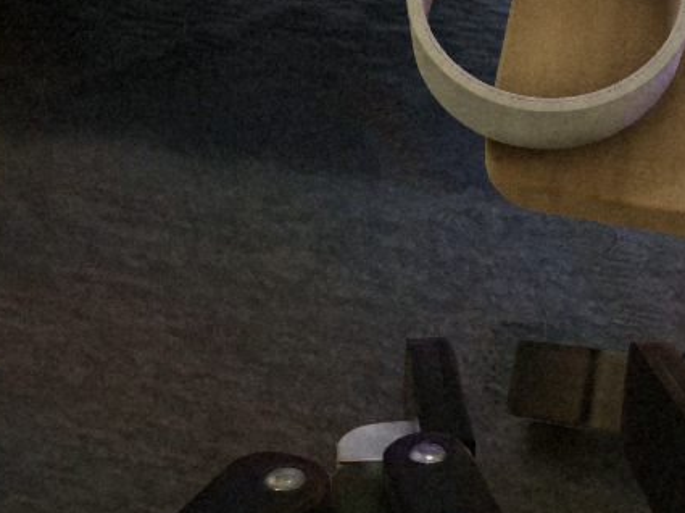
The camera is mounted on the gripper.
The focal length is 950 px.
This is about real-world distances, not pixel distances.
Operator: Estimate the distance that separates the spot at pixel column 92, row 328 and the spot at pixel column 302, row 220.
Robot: 27 cm.
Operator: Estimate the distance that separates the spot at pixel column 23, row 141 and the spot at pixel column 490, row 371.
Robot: 64 cm.
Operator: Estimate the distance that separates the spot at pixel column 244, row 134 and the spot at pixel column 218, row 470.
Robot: 40 cm.
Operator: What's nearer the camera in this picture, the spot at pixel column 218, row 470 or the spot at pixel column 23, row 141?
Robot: The spot at pixel column 218, row 470.
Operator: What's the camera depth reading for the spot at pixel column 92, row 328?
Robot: 110 cm.
